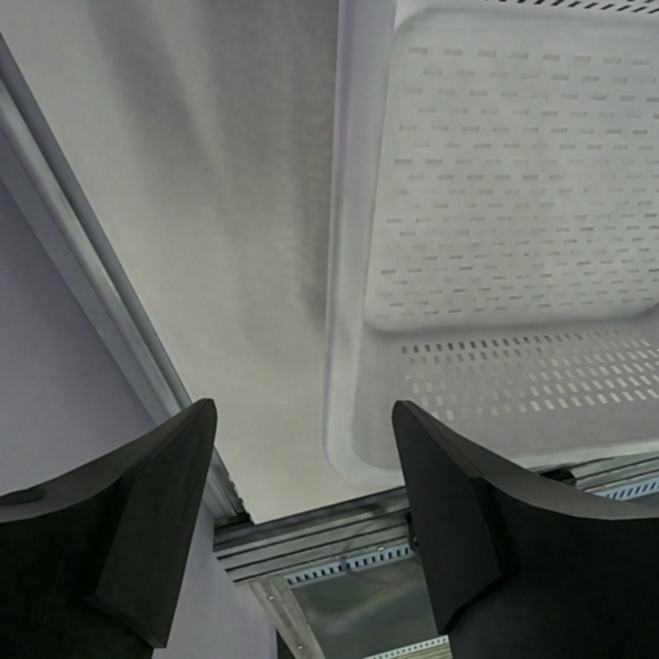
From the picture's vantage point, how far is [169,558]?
10.2 cm

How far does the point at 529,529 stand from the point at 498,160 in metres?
0.241

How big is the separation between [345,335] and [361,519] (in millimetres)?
364

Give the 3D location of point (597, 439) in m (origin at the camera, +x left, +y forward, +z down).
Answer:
(-0.172, 0.255, 0.071)

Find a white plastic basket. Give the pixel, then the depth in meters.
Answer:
(364,218), 0.139 meters

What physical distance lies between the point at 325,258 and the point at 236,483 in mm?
239

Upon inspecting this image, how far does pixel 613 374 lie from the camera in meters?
0.296

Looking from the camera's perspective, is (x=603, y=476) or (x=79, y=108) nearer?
(x=79, y=108)

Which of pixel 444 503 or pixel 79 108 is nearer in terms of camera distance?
pixel 444 503

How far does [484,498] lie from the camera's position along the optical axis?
0.078m

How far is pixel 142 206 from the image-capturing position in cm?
22.6

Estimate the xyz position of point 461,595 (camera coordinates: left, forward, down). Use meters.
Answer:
(-0.029, 0.089, 0.059)

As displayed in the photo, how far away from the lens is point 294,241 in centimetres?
25.3

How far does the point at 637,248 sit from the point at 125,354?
0.404 m

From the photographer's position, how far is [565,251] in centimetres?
29.4

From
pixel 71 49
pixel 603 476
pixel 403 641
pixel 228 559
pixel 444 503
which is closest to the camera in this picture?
pixel 444 503

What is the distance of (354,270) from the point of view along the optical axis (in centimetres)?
15.1

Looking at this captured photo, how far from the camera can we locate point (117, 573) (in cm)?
7.5
